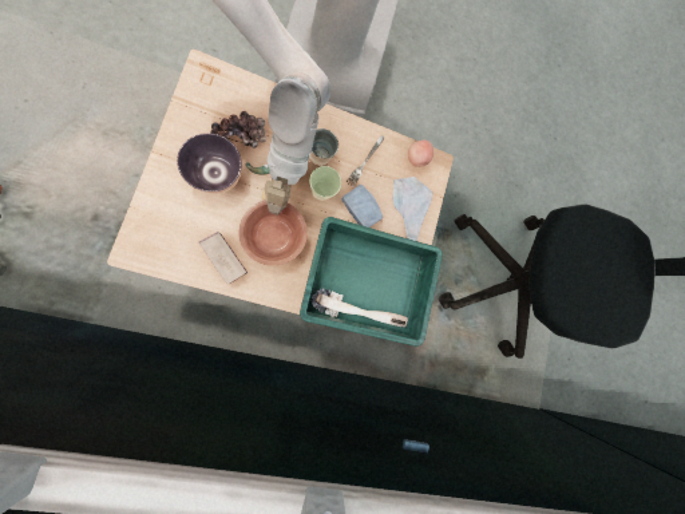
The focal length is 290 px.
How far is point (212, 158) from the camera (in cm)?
75.6
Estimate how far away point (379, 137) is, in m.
0.867
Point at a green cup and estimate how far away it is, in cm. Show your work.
Location: (321, 182)
Edges: (325, 165), (325, 199)
Apparent size = 199 - 165 = 34 px
Real size ≈ 9.5 cm
Distance from the camera = focal length · real size / apparent size = 290 · 9.5 / 34 = 81.0 cm
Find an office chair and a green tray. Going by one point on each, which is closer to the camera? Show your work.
Office chair: at (608, 267), depth ≈ 96.7 cm
Green tray: at (360, 275), depth ≈ 81.9 cm
Compare the depths: 81.9 < 96.7
Closer to the camera: green tray
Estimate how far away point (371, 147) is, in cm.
85.9
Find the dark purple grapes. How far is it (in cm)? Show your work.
Location: (246, 125)
Edges: (237, 136), (246, 111)
Apparent size = √((246 - 237)² + (136 - 111)²) = 27 px
Real size ≈ 6.7 cm
Distance from the camera = focal length · real size / apparent size = 290 · 6.7 / 27 = 72.0 cm
